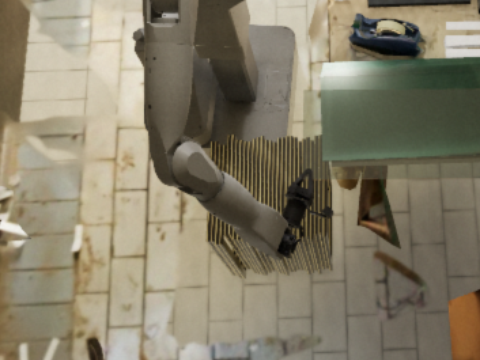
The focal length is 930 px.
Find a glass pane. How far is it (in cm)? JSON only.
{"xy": [408, 120], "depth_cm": 266.9}
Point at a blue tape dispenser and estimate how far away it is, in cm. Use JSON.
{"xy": [382, 41], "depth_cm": 277.0}
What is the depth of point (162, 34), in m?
2.19
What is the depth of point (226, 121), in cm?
339.7
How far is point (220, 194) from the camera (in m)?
2.31
